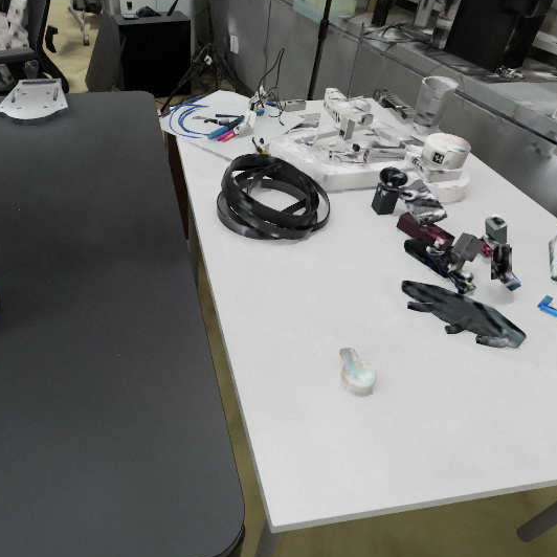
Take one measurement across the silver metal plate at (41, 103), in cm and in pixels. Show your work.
Physical size ≈ 17.7 cm
Edges: (0, 104), (65, 100)
Size in the image = √((65 - 0)² + (104 - 100)²) = 65 px
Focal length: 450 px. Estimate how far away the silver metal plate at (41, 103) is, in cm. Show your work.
Depth = focal length · physical size / size in the image = 450 · 17.7 / 65 = 122.5 cm
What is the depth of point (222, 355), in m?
1.585
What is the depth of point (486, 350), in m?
0.743
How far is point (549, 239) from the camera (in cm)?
97.1
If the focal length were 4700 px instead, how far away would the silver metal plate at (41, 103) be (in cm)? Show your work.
Depth = focal length · physical size / size in the image = 4700 · 17.7 / 65 = 1279.8 cm
